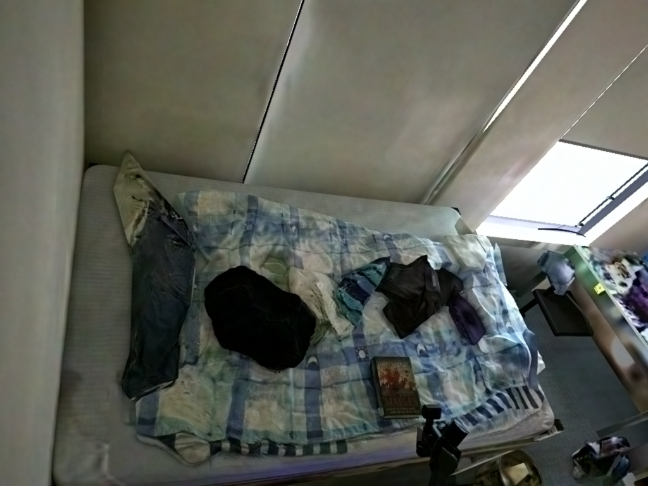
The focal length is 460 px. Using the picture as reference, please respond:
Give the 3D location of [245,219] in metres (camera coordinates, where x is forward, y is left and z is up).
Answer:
(2.136, 0.360, 0.109)

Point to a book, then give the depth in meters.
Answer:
[392,400], 1.795 meters

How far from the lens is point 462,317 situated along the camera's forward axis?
2247mm

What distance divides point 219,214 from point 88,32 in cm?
85.4

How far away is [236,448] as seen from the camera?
1590 mm

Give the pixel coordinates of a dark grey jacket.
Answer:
(403,320)

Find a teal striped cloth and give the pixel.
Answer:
(359, 280)

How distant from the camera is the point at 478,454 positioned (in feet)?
7.419

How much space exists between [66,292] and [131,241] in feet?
1.295

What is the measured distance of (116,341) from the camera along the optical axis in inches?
65.99

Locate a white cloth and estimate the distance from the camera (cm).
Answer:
(313,295), 198.3 cm

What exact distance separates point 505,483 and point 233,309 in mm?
1949

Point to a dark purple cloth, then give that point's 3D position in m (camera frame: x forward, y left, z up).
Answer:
(462, 312), at (2.273, -0.677, -0.343)

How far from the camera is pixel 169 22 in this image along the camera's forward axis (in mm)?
1765

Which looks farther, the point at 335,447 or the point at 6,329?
the point at 335,447

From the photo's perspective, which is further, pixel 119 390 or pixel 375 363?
pixel 375 363

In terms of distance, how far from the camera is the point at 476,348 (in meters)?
2.209

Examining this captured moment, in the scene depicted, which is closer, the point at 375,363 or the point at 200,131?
the point at 375,363

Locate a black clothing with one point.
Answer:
(262,314)

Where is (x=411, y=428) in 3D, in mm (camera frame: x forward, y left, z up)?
(1847, -349, -737)

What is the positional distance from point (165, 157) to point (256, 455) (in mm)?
1436

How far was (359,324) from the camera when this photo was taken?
80.83 inches

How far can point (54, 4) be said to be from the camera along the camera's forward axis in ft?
3.033
